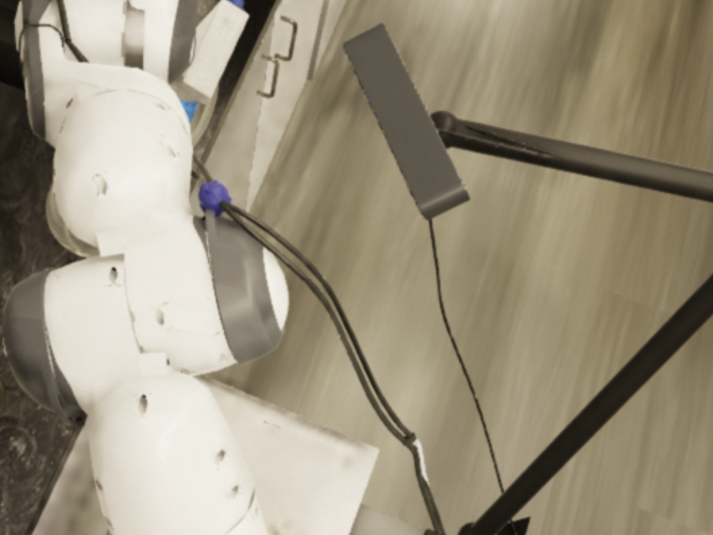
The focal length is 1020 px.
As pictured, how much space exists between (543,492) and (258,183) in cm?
87.0

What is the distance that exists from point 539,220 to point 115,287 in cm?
177.5

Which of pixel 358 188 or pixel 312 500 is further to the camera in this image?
pixel 358 188

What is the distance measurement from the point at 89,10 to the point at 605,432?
157.2 cm

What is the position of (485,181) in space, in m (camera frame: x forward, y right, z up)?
(2.422, 0.304, 0.203)

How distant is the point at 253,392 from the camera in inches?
83.53

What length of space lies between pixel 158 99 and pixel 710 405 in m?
1.79

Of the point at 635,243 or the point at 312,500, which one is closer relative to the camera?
the point at 312,500

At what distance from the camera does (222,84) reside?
4.581 feet

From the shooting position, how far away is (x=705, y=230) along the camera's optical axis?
2468mm

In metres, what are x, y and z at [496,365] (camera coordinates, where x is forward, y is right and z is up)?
(2.237, 0.302, -0.211)

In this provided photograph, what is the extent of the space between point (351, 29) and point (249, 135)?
0.90 meters

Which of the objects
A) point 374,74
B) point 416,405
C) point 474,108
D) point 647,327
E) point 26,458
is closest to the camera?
point 374,74

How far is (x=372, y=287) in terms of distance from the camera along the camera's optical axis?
7.425 ft

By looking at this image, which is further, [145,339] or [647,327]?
[647,327]

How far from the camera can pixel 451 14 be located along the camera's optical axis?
8.565 ft

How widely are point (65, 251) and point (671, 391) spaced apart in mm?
1495

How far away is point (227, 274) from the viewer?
2.421ft

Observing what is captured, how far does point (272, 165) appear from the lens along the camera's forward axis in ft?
7.70

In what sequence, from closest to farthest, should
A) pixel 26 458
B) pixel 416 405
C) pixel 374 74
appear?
pixel 374 74
pixel 26 458
pixel 416 405

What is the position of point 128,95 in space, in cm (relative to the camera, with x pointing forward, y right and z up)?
(80.6, -18.2, 13.8)

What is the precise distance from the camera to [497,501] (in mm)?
1122

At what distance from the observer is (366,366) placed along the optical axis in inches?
32.45
